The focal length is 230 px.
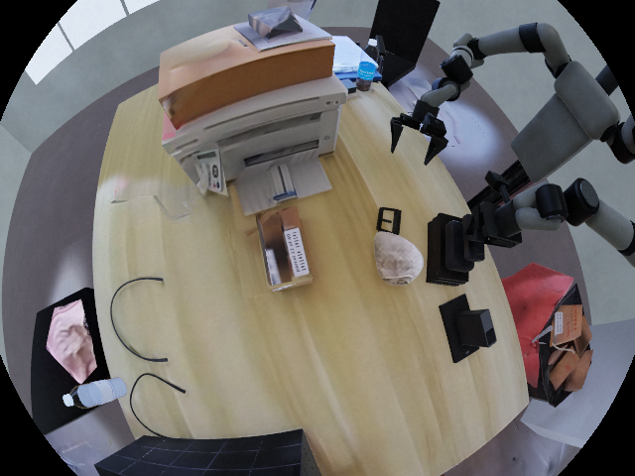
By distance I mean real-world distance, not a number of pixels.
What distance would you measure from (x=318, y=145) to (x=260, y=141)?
0.164 meters

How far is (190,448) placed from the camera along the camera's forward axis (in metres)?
0.326

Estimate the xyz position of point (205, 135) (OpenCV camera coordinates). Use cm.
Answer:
(-21.8, -20.1, 38.9)

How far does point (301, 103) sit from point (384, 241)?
1.138 ft

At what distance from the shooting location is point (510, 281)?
1.036 meters

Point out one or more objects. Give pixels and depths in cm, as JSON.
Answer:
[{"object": "small open cardboard box", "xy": [273, 240], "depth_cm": 55.3}, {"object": "silvery-grey wedge", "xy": [284, 25], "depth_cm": 32.7}, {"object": "white printer", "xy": [287, 120], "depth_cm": 45.7}]

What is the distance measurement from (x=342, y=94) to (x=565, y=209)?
0.463 metres

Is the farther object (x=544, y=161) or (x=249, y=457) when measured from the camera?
(x=544, y=161)

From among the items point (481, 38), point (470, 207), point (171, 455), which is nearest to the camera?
point (171, 455)

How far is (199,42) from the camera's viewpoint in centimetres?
35.7

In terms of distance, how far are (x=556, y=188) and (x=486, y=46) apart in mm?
532

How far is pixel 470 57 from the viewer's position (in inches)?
15.74

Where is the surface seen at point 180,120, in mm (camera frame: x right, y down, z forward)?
(-262, -224, 351)

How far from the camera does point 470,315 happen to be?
430 millimetres

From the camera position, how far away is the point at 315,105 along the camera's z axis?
1.406 feet

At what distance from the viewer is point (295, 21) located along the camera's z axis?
352 mm

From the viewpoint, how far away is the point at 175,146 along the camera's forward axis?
374mm

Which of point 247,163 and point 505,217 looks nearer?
point 505,217
